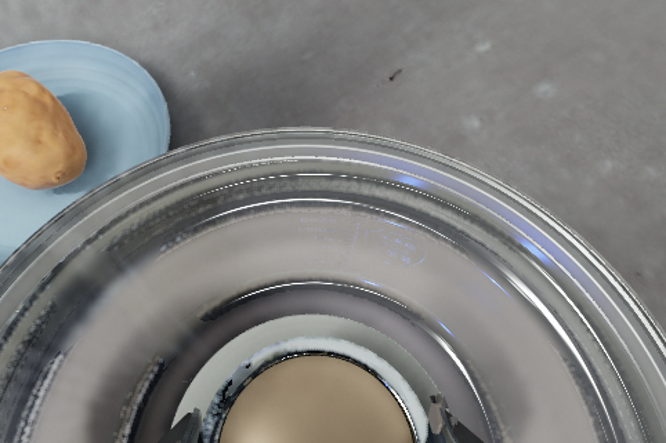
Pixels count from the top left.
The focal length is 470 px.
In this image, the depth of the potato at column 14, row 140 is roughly 0.299 m.
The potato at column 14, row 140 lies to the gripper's left.
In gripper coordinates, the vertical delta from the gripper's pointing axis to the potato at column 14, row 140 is 0.033 m up.
